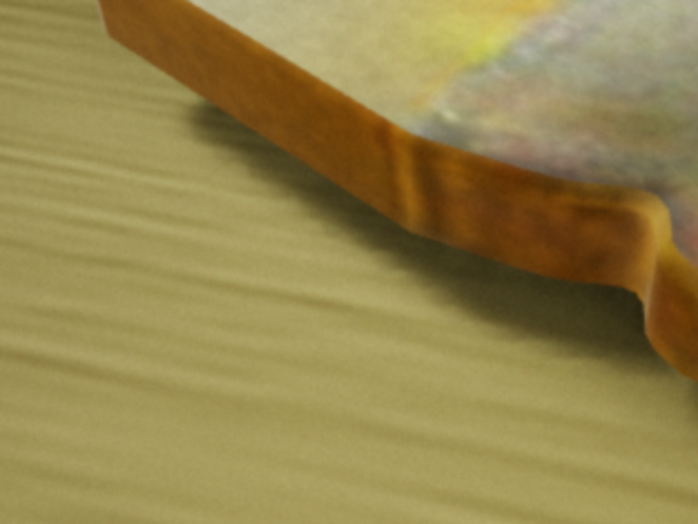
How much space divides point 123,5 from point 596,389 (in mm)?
74

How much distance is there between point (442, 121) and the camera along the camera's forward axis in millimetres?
120

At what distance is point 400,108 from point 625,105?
0.023 metres

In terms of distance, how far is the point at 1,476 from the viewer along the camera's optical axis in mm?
132

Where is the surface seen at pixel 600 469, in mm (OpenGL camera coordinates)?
(27, -22, -127)

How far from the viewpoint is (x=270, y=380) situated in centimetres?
13.8

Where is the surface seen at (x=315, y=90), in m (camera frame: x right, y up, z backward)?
(-0.003, 0.018, -0.126)

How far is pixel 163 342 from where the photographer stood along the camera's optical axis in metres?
0.143

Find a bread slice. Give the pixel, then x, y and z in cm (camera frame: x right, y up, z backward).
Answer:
(580, 88), at (2.4, 1.8, -12.2)

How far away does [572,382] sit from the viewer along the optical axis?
0.134 m

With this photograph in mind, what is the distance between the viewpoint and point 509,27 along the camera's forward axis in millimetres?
130

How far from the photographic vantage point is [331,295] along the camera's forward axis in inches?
5.75

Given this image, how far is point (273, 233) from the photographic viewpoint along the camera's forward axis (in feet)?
0.505
